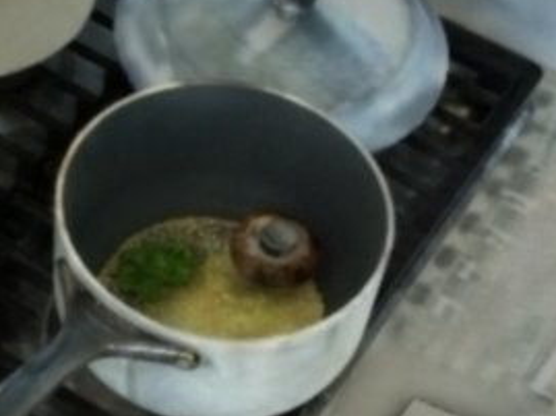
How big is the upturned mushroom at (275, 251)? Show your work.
True size ≈ 5.9 cm
Opposite edges: (229, 251), (322, 251)
Apparent size = 322 − 229 = 93 px
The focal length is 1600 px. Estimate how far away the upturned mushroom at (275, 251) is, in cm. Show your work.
Distance = focal length × true size ÷ apparent size = 1600 × 5.9 ÷ 93 = 101.5 cm
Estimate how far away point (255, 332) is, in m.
0.999
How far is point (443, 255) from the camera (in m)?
1.123
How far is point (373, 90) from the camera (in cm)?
111.4
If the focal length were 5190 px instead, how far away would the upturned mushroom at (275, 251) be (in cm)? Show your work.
Distance = focal length × true size ÷ apparent size = 5190 × 5.9 ÷ 93 = 329.3 cm
